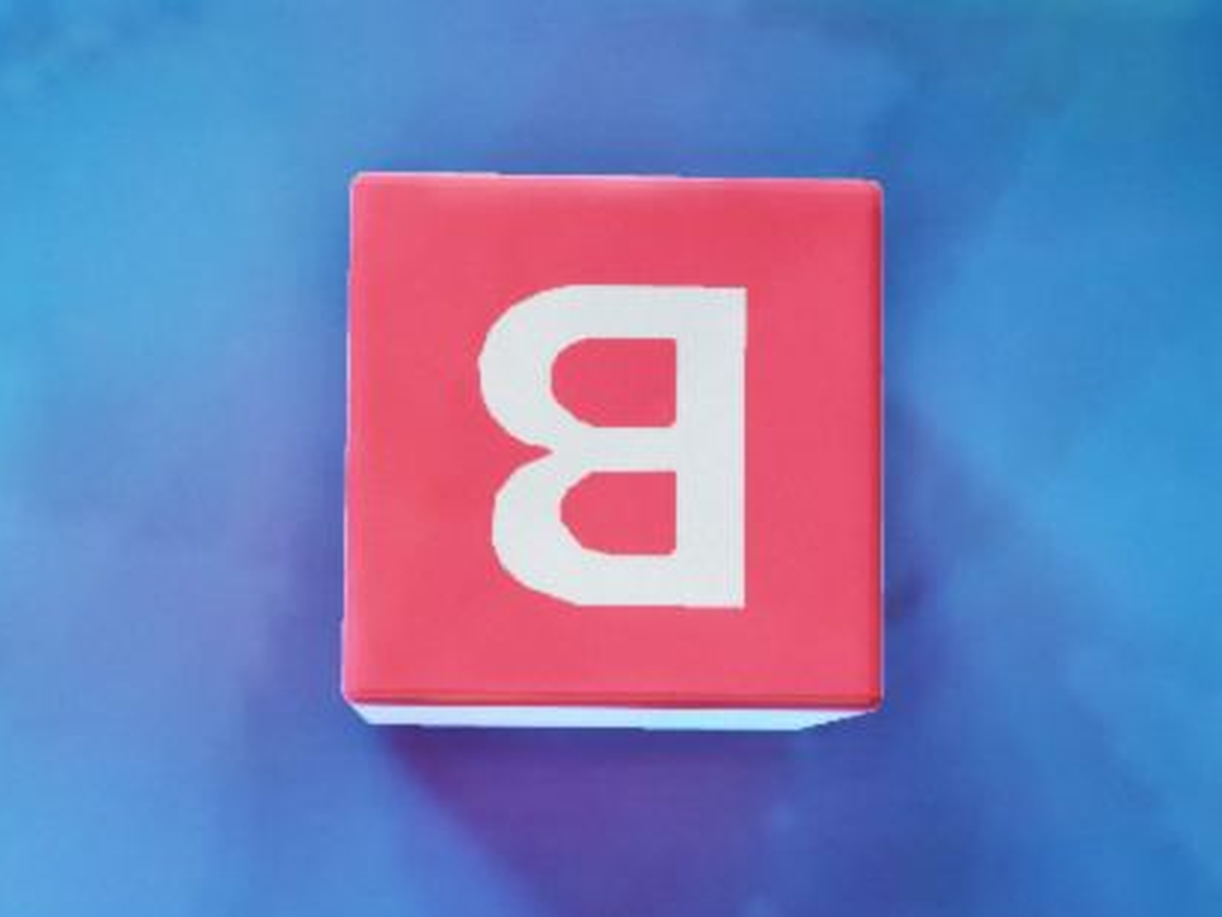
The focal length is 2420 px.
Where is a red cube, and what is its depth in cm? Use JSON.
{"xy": [698, 342], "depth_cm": 13.4}
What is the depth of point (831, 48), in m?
0.166
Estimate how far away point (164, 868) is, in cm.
16.2
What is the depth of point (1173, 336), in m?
0.165
